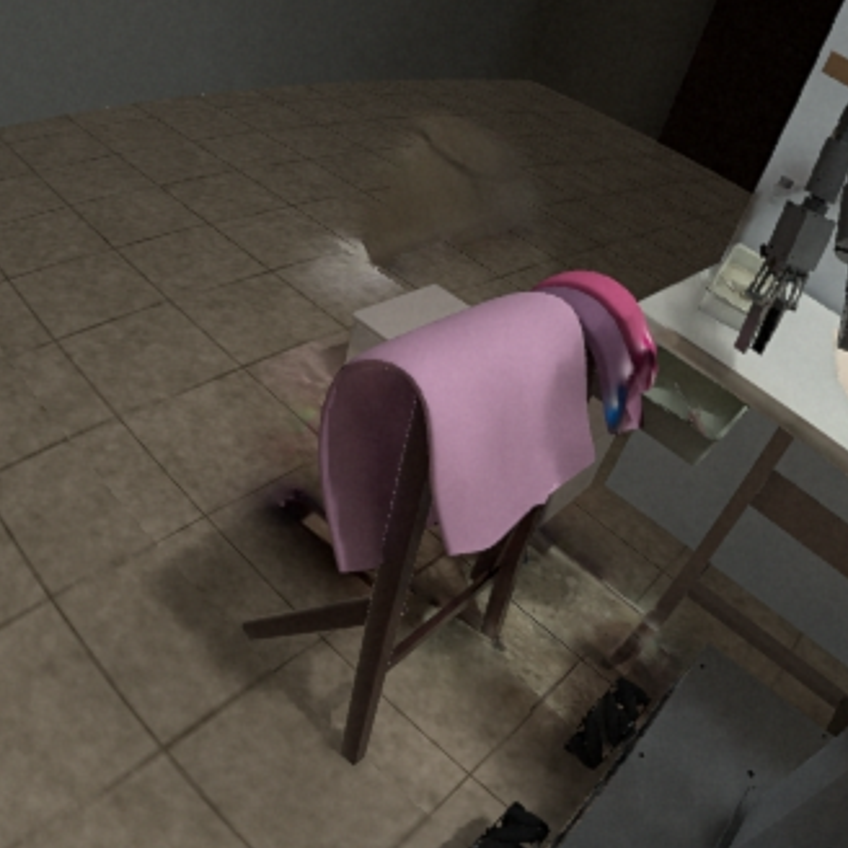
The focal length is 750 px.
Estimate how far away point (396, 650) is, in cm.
120.1
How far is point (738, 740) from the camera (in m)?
1.120
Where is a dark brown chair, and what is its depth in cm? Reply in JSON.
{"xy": [360, 714], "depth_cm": 112.5}
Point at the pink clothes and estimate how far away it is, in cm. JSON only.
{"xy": [489, 352], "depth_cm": 75.7}
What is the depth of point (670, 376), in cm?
120.9
